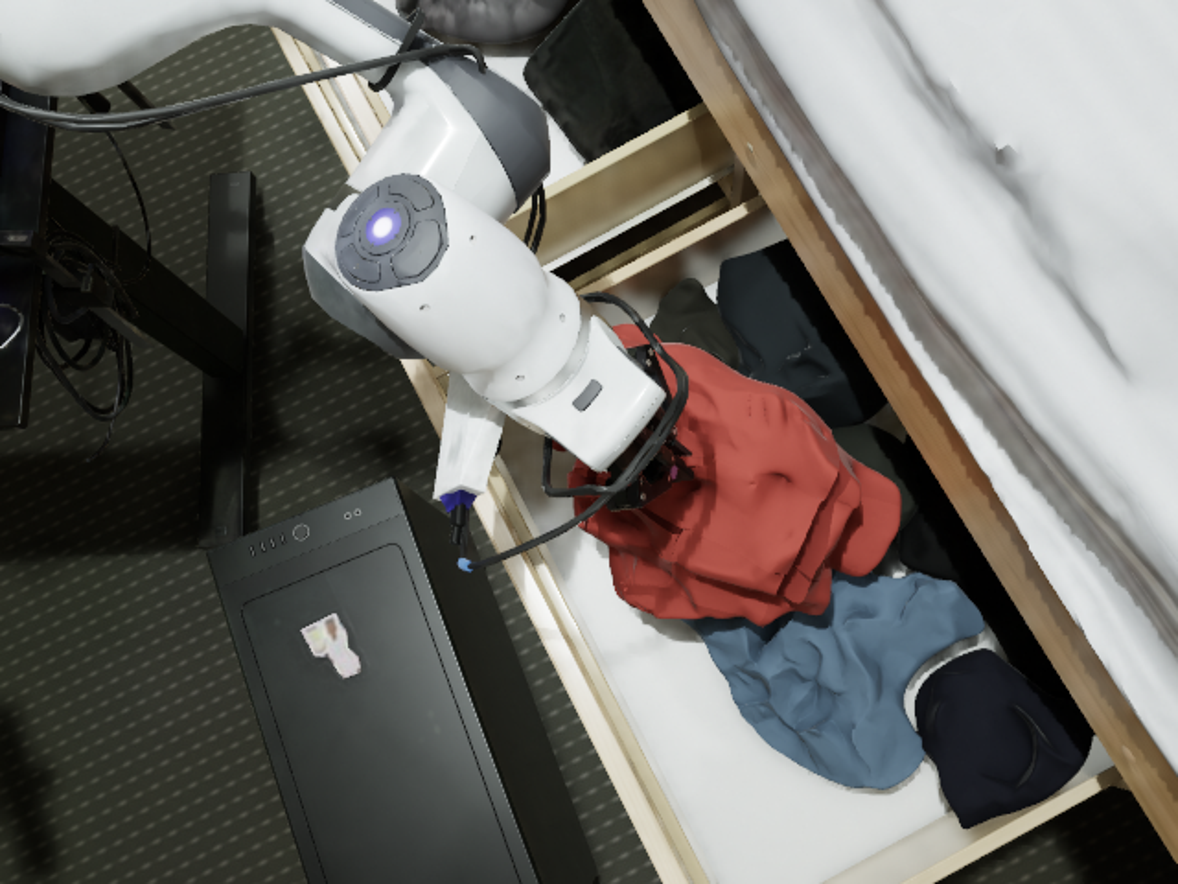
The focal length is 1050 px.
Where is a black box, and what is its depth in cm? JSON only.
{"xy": [450, 735], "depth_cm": 113.6}
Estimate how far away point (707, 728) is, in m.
1.021
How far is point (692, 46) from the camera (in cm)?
82.8
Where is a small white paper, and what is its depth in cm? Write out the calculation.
Position in the image: (330, 636)
Edges: (318, 620), (349, 677)
Span in pixels = √((349 - 318)² + (677 - 620)²) = 65 px
Actual span ≈ 7.2 cm
Depth = focal length × actual span / span in pixels = 1050 × 7.2 / 65 = 116.3 cm
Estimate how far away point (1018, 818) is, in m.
0.854
